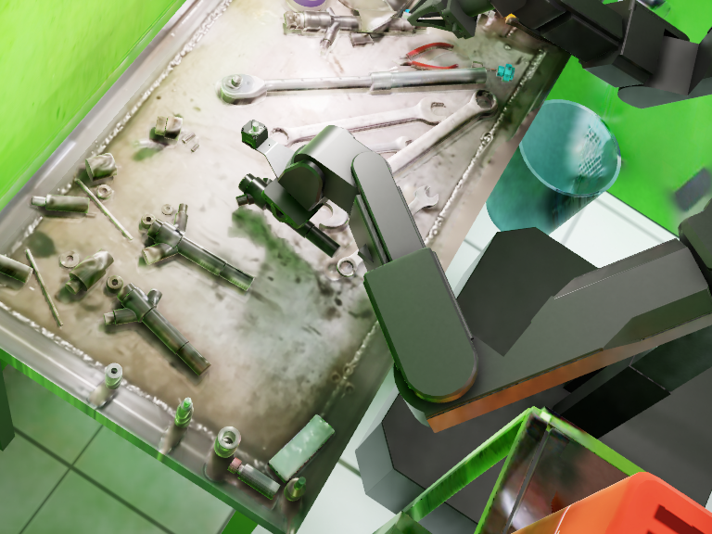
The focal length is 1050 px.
Prompt: Depth reading at the dark grey injector assembly @ (330, 24)? Tell me briefly.
Response: About 160cm from the camera.

Prompt: How far is the grey ratchet wrench @ (251, 94) from where the picture was taken? Tell me briefly.
Response: 152cm, roughly.

Prompt: Check: the fuel injector @ (171, 235) nearer than 230cm to camera? (yes/no)
Response: yes

Prompt: camera to the spot at pixel (380, 447) longer than camera to the large silver wrench @ (425, 140)? (yes/no)
Response: yes

Prompt: Tell me the distance from the viewpoint to the spot at pixel (548, 6). Tell me briefly.
Response: Around 146cm.

Prompt: Find the distance between the spot at pixel (175, 351) and the grey ratchet wrench @ (251, 94). Tell me briefly.
Response: 41cm or so.

Prompt: Distance of the spot at pixel (553, 104) from the lens? Tell me briefly.
Response: I'd say 226cm.

Prompt: Depth reading at the spot at pixel (525, 285)? Tell me briefly.
Response: I'd estimate 209cm.

